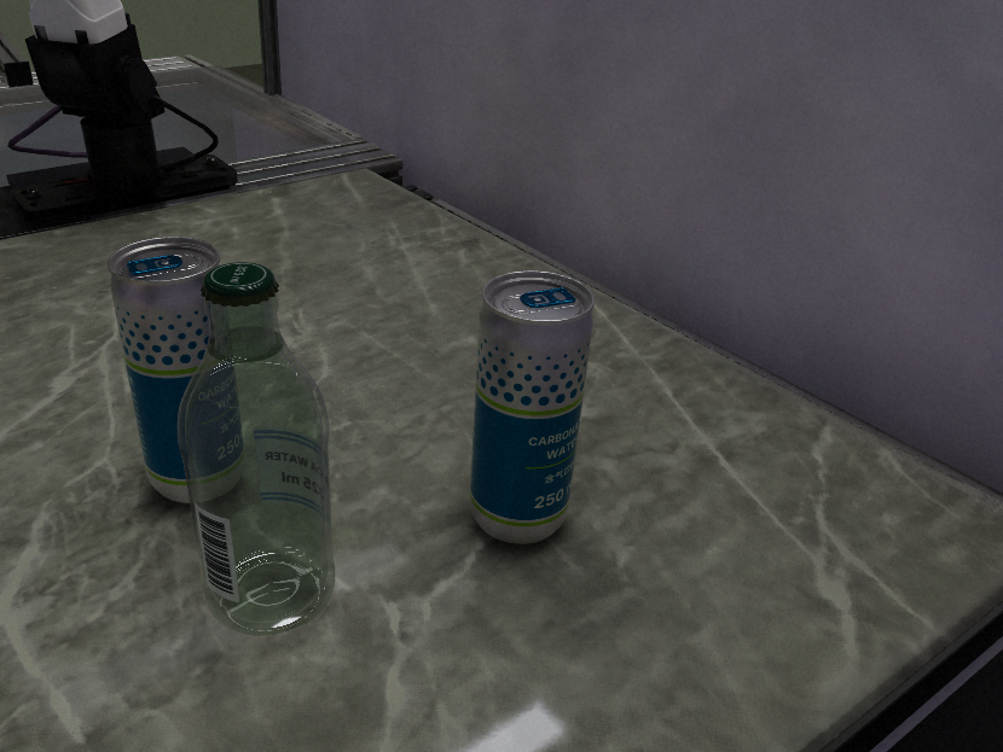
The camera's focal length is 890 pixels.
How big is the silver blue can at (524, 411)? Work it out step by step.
Actual size ≈ 13.9 cm
Endpoints: (509, 542), (542, 271)
Size in pixels = √((542 - 509)² + (542 - 271)²) = 273 px
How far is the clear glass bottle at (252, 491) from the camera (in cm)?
37.0
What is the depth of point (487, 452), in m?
0.440
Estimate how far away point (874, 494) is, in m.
0.512
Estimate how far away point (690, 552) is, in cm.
46.6
